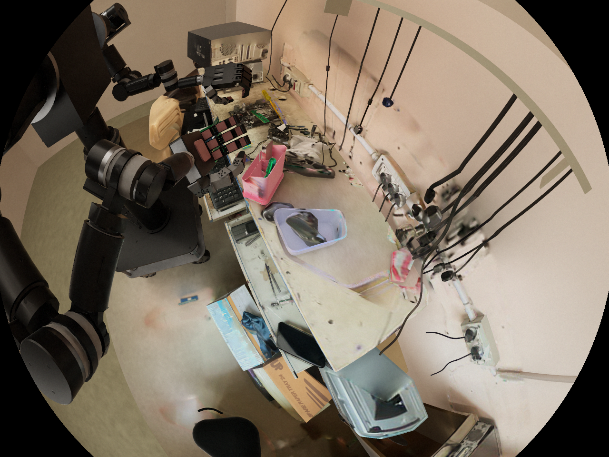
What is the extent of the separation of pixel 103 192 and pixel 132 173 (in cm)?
7.1

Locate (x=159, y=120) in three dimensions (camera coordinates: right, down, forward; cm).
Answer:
(-109.9, -82.1, 121.9)

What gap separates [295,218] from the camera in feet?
2.025

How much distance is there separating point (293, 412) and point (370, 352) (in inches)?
25.11

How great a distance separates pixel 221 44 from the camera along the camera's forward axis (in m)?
0.700

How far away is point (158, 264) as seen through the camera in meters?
1.054

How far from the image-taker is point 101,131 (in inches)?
17.31

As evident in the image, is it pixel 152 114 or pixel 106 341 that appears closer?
pixel 106 341

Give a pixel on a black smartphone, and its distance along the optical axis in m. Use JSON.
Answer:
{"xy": [291, 343], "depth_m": 0.593}

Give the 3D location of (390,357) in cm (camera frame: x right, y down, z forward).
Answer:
(37.8, 56.5, 76.6)

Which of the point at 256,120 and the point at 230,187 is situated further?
the point at 256,120

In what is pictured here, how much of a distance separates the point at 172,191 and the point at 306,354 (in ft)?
3.745

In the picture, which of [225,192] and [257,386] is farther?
[257,386]

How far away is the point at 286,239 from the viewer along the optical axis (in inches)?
25.71

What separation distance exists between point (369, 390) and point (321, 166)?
82.6cm

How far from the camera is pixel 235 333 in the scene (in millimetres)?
974

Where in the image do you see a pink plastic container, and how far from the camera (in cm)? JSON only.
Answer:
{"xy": [258, 186], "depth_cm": 61.8}

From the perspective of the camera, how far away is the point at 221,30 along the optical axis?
0.741 meters

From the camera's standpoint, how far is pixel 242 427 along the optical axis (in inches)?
30.99
